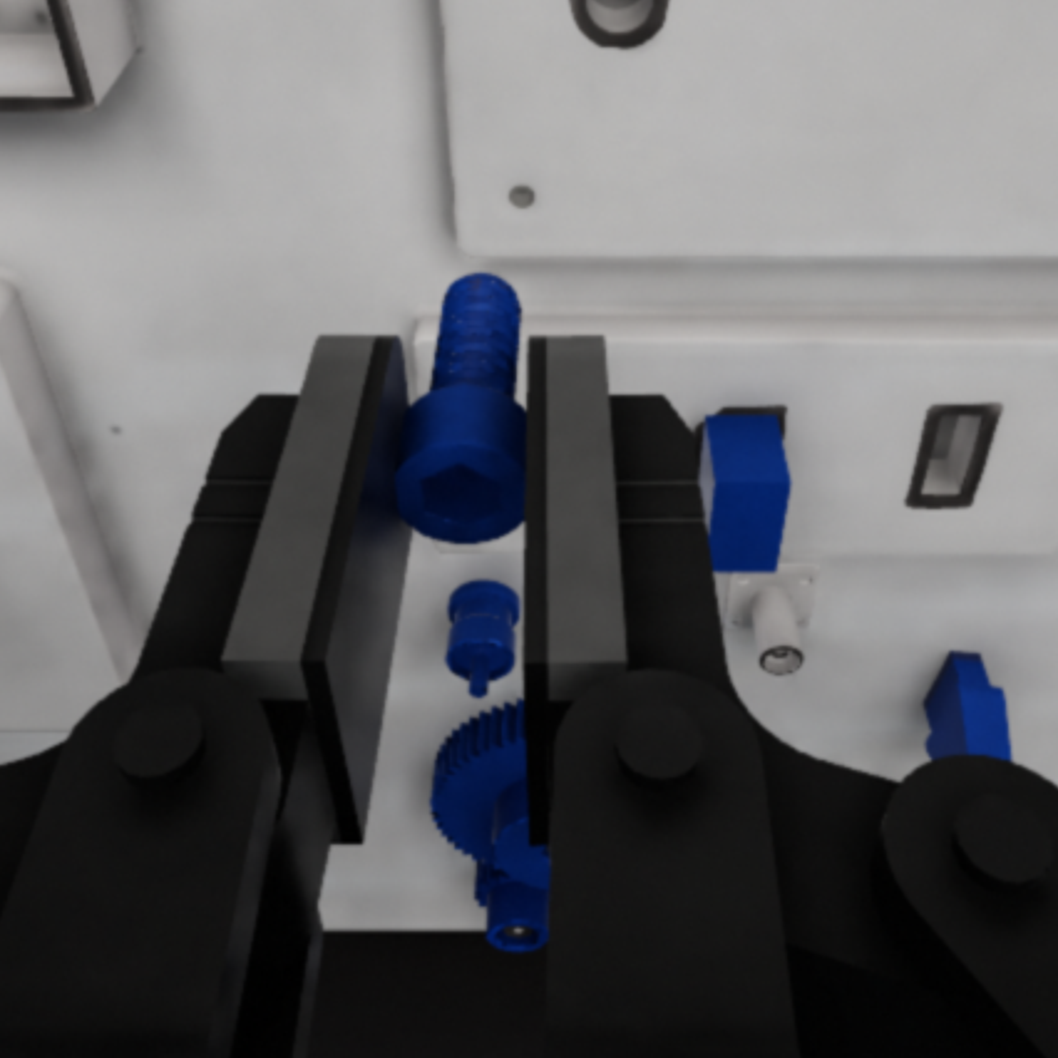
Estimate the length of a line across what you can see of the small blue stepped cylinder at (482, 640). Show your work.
Actual size ≈ 2.3 cm
Endpoints: (480, 697), (485, 579)
Size in the image = √((485 − 480)² + (697 − 579)²) = 118 px
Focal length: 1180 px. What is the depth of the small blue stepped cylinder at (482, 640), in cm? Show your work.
Depth = focal length × actual size / size in the image = 1180 × 2.3 / 118 = 23.0 cm
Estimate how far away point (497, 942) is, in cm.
28.7
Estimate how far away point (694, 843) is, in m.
0.06
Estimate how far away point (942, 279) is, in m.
0.19
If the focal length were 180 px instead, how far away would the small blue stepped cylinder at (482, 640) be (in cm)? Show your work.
Depth = focal length × actual size / size in the image = 180 × 2.3 / 118 = 3.5 cm
